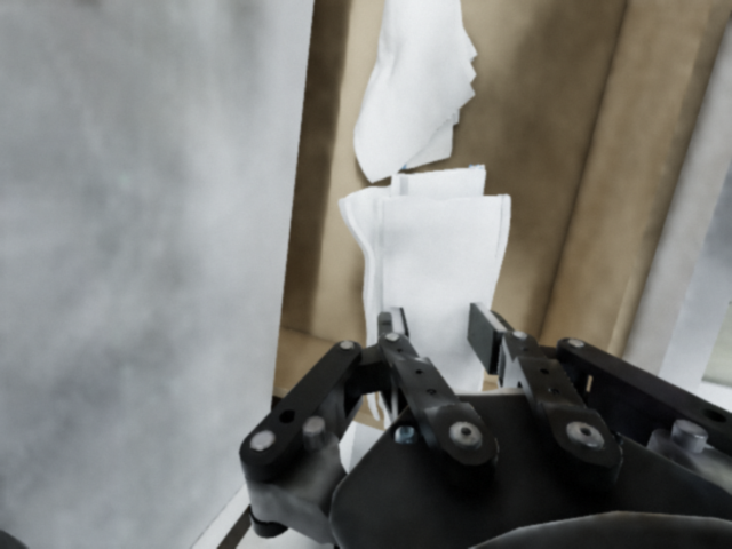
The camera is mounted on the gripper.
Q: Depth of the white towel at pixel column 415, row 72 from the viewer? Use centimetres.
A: About 27 cm
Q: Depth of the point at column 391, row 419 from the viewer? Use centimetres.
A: About 11 cm
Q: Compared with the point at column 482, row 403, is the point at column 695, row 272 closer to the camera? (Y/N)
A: N
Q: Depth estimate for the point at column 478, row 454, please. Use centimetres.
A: About 6 cm
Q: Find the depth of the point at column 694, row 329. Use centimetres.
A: About 16 cm
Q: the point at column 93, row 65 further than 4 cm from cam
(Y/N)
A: Y
